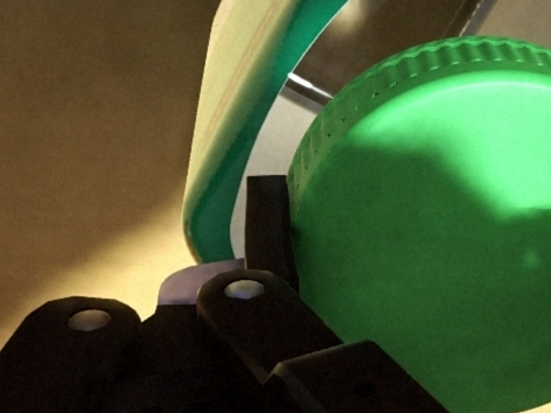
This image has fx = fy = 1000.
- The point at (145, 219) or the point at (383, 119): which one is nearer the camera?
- The point at (383, 119)
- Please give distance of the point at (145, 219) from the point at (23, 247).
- 47 mm
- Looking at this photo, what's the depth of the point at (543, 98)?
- 136 mm
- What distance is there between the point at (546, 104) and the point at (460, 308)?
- 33 mm
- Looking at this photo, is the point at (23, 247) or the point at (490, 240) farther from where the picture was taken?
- The point at (23, 247)
